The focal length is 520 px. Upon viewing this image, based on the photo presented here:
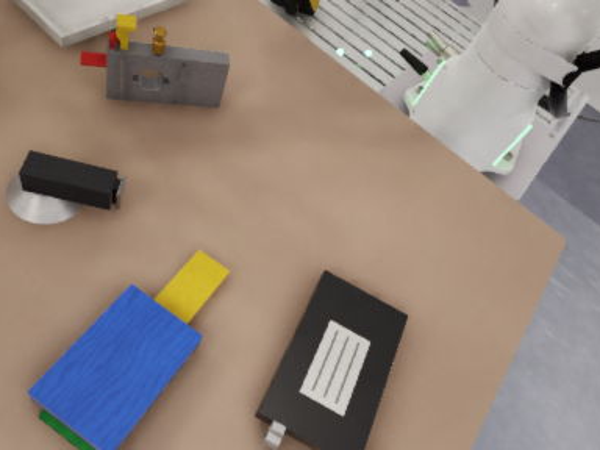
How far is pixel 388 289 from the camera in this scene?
441 millimetres

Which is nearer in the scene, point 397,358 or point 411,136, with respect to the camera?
point 397,358

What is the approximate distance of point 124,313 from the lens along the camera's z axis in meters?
0.339

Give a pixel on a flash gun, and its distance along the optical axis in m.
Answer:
(39, 197), 0.372 m

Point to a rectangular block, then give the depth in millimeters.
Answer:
(125, 339), 330 millimeters

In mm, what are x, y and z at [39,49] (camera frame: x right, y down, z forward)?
(-242, -163, 467)

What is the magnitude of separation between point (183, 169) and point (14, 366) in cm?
20.3

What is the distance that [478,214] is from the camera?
525 mm

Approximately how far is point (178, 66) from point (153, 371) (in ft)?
0.853

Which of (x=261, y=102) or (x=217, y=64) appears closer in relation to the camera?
(x=217, y=64)

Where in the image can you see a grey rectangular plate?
[177,83]

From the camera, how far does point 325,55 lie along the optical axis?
592 millimetres

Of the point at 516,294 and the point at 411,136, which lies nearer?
the point at 516,294

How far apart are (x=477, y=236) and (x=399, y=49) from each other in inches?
18.59

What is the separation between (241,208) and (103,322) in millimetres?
155

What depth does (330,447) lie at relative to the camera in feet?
1.119

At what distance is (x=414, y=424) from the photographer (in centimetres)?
38.3

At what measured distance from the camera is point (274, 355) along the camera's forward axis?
0.377 m

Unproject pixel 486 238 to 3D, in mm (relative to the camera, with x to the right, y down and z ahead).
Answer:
(180, 13, 511)

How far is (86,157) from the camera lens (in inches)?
16.50
